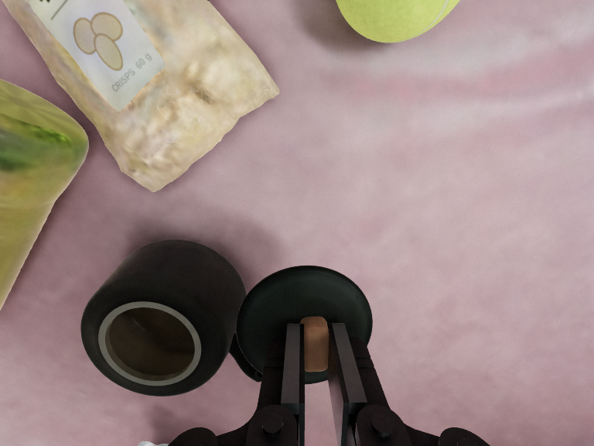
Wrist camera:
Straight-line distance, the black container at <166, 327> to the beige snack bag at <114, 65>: 178 mm.
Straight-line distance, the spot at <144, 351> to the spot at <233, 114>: 179 mm.
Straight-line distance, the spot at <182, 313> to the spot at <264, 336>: 61 mm.
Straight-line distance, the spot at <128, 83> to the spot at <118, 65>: 9 mm.
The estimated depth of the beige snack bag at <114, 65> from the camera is 137 mm.
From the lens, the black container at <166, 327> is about 209 mm away.
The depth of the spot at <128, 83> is 138 mm.
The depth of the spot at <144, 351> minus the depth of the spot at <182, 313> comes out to 47 mm.
